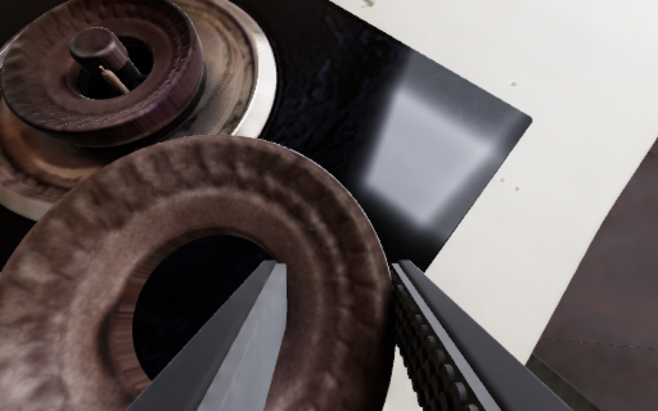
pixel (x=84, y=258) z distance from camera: 4 in
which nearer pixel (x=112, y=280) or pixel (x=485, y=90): pixel (x=112, y=280)
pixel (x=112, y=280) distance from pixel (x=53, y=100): 6 in
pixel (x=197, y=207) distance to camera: 4 in
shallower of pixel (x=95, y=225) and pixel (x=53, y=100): pixel (x=95, y=225)
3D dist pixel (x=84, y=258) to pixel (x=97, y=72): 6 in
